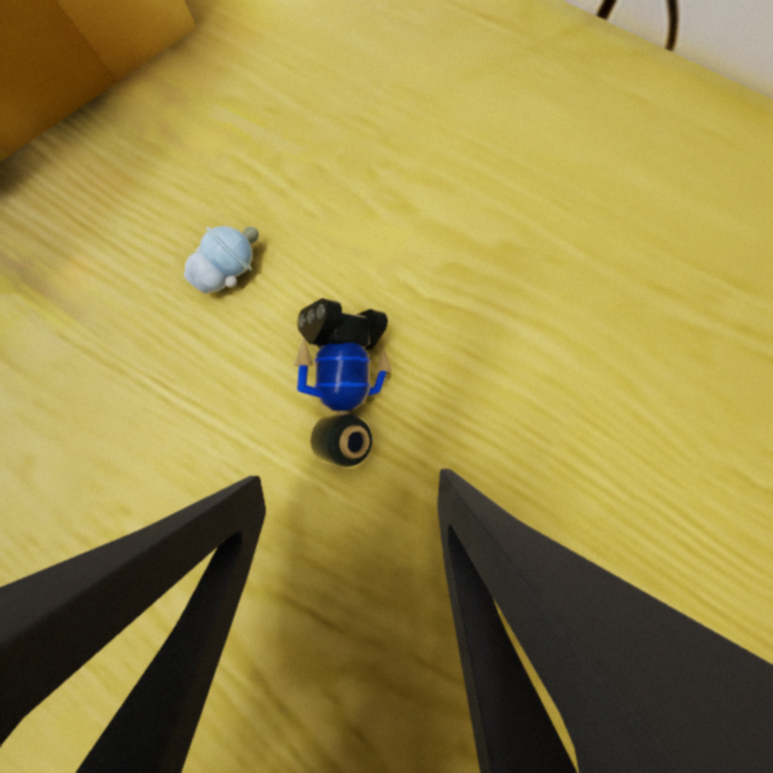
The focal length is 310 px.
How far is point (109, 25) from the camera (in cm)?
14.9
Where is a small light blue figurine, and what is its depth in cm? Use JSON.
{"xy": [215, 257], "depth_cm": 12.9}
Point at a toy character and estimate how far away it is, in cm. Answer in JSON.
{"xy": [331, 442], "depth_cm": 11.0}
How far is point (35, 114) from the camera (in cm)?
15.4
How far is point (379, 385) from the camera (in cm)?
13.1
